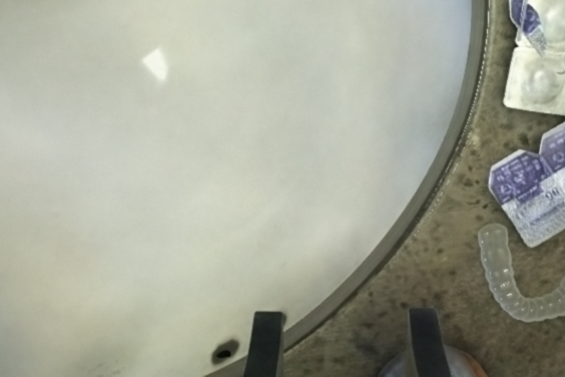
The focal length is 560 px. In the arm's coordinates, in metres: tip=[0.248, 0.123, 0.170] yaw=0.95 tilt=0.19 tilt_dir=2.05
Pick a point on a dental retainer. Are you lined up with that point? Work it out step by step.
Dental retainer: pixel (529, 310)
Going straight down, the gripper lands at: (304, 162)
Gap right in the image ≈ 0.109 m
Gap up in the image ≈ -0.054 m
Image right, in the arm's axes = (cos(yaw), sin(yaw)) = (cos(0.95), sin(0.95)) = (0.582, 0.813)
Image up, in the arm's axes = (-sin(yaw), cos(yaw)) = (-0.813, 0.582)
Move = gap right × image right + gap up × image up = 0.109 × (0.582, 0.813) + (-0.054) × (-0.813, 0.582) = (0.107, 0.057) m
New position = tip + move = (0.248, 0.123) + (0.107, 0.057) = (0.355, 0.180) m
Length of the move = √(0.107² + 0.057²) = 0.121 m
Lined up (within 0.02 m)? 0.121 ≥ 0.02, so no
